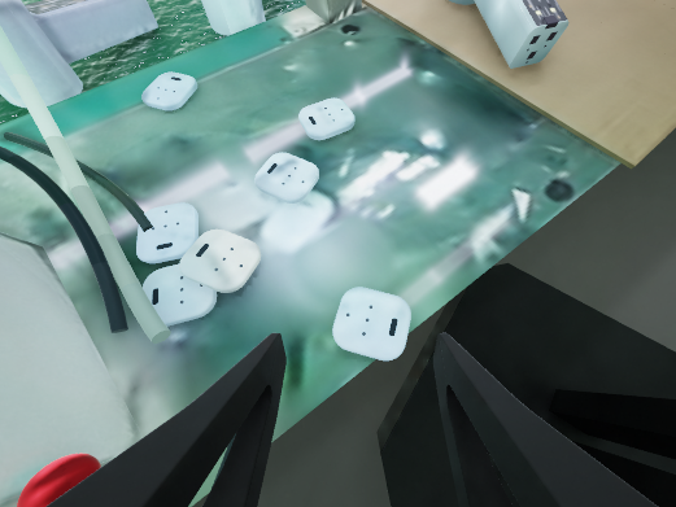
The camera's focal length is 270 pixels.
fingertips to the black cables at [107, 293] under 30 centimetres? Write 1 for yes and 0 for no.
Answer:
1
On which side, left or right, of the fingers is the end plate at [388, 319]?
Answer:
Easy: right.
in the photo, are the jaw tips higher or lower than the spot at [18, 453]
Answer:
In the photo, the jaw tips appear higher than the spot at [18, 453].
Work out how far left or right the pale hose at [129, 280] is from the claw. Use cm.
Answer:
Close to 11.6 centimetres left.
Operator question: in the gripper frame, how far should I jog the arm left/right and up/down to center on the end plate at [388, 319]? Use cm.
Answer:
The alignment correction needed for the end plate at [388, 319] in the tool frame is 1.4 centimetres right and 2.3 centimetres down.
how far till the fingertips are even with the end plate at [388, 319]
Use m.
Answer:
Around 0.036 metres to go.
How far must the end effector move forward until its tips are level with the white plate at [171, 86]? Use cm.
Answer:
That'd be 17.9 centimetres.
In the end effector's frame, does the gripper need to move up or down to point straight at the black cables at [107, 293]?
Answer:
To aim directly at the black cables at [107, 293], the end effector must shift, in its own frame, down.
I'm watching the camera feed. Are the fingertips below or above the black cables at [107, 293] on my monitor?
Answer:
The fingertips appear below the black cables at [107, 293] in the image.
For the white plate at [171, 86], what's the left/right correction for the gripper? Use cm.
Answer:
Roughly 14.4 centimetres left for the white plate at [171, 86].
